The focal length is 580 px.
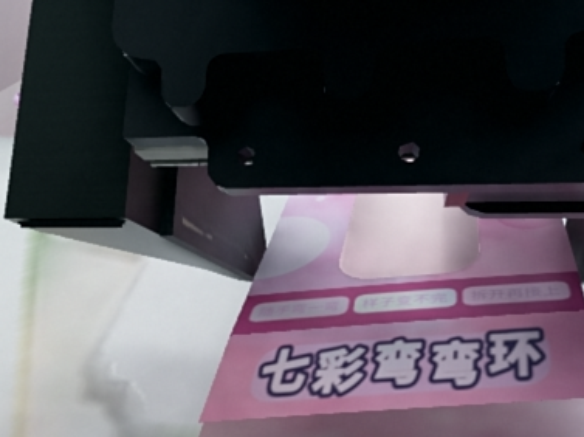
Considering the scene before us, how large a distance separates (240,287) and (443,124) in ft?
0.69

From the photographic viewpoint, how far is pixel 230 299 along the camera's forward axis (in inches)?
10.44

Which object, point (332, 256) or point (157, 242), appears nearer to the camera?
point (157, 242)

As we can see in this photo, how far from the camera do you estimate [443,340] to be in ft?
0.39

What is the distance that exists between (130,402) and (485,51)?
7.72 inches

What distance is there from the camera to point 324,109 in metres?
0.07

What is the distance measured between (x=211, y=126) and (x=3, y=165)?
39.6 centimetres

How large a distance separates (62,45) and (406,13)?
64mm

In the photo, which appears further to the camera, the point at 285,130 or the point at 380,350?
the point at 380,350

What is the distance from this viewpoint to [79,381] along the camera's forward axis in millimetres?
232

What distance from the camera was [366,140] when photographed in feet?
0.23

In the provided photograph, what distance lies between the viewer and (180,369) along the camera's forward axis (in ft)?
0.76

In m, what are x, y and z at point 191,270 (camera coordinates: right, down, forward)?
(-0.050, 0.026, 0.287)

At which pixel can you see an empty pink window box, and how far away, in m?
(470, 385), 0.110 m

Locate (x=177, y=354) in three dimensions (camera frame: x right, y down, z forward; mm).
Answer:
(-48, 57, 239)

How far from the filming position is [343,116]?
71 mm

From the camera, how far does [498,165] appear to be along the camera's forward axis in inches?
2.64
